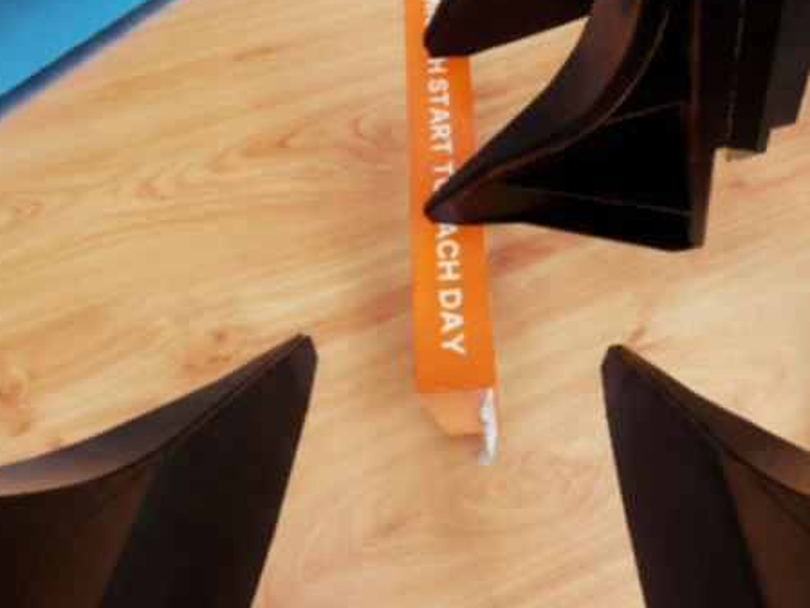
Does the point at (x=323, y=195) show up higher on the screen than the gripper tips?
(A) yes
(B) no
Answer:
A
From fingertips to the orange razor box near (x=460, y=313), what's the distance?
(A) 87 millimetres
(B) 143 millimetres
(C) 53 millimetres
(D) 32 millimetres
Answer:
D
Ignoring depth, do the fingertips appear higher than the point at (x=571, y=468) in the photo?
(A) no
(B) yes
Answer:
B
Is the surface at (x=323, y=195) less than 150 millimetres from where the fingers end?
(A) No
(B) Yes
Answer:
A
